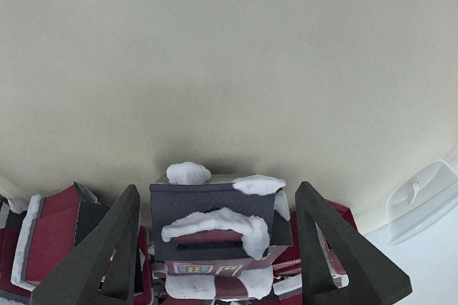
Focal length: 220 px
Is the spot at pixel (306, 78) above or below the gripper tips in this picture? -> Above
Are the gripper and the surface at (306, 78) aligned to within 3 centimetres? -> Nope
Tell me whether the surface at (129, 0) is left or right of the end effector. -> Left
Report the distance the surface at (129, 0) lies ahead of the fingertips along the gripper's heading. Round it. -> 2 centimetres
